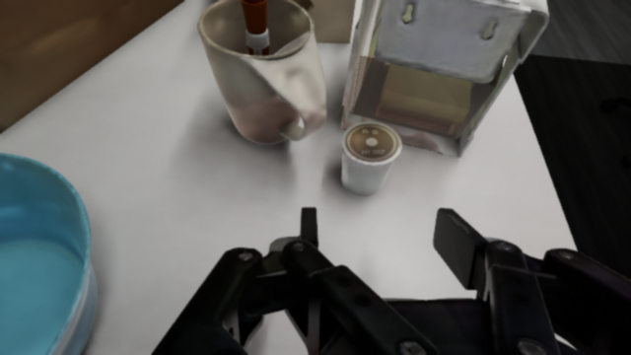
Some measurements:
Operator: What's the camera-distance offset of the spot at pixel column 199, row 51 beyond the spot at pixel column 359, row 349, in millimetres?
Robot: 307 mm
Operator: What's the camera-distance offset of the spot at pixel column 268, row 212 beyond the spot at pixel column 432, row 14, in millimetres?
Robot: 56 mm
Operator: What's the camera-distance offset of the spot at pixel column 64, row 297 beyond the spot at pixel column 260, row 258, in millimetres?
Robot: 109 mm
